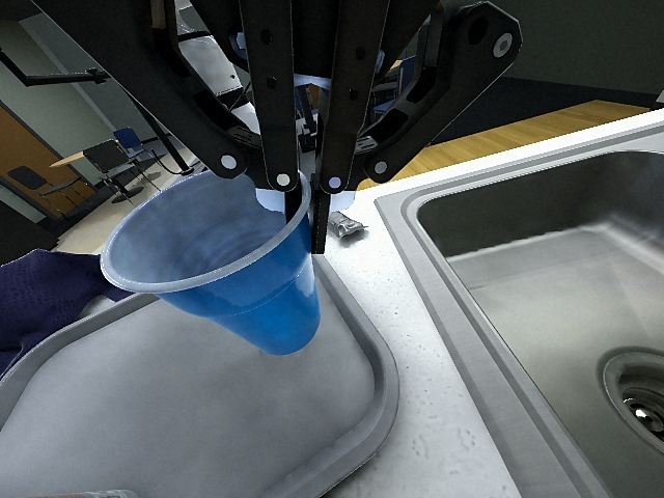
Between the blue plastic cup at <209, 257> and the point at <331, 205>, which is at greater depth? the blue plastic cup at <209, 257>
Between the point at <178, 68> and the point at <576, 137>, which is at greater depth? the point at <576, 137>
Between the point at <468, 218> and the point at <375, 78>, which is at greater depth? the point at <468, 218>
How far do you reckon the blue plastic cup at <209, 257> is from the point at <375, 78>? 0.136 metres
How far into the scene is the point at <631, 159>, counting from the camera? 0.325 metres
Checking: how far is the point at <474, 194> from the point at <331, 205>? 0.350 metres
